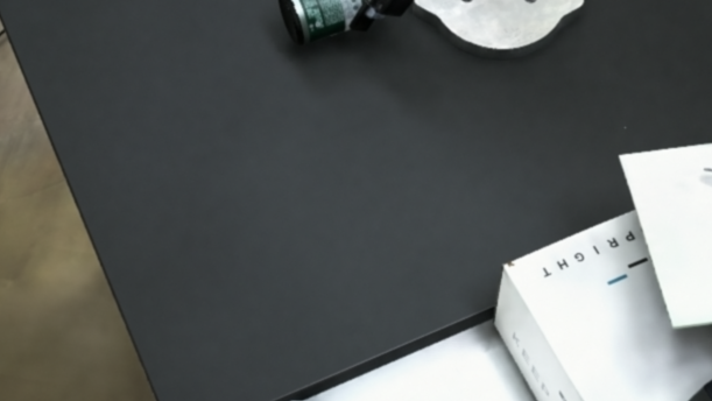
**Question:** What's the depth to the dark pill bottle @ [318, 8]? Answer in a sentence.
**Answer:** I'd estimate 1.229 meters.

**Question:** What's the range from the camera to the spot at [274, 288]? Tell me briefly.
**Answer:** Approximately 1.133 meters.

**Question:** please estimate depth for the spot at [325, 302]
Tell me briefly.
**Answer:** 1.125 meters from the camera.

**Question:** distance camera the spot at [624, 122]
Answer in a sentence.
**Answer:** I'd estimate 1.239 meters.

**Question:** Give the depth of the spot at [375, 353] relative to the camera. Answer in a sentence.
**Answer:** I'd estimate 1.096 meters.

